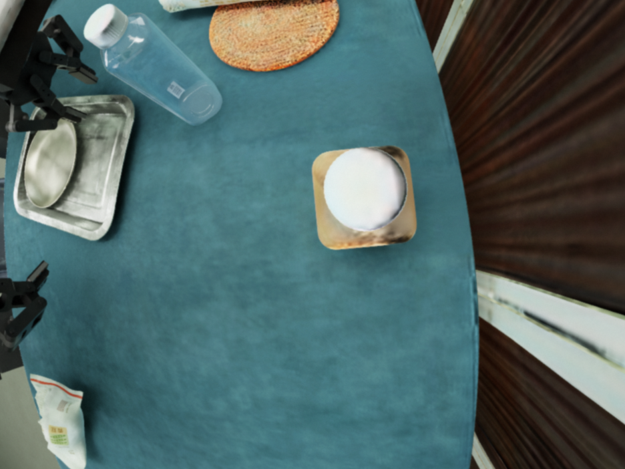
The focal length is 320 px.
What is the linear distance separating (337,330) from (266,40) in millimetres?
318

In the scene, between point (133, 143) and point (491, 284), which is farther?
point (133, 143)

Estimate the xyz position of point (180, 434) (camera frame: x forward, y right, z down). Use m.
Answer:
(0.333, -0.166, 0.255)

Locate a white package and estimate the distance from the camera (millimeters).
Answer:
(55, 394), 305 millimeters

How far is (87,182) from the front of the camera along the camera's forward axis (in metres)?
0.349

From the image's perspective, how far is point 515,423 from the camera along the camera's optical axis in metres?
0.379

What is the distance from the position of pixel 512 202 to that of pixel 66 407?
594 millimetres

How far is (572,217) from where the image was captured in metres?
0.187

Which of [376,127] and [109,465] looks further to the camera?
[109,465]

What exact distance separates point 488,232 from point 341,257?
19.6 centimetres

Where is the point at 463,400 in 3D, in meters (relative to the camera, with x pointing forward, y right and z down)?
(0.288, 0.161, 0.177)

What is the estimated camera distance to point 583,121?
170 mm

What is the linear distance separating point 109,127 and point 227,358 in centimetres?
32.0

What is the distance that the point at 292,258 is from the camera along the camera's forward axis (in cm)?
31.3

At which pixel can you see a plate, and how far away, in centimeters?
(46,147), 36.3 centimeters

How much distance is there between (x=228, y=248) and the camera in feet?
1.058

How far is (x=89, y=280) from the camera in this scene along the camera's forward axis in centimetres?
35.0

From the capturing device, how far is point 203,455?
12.93 inches

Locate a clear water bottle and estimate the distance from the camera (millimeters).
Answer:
(157, 65), 208 millimeters
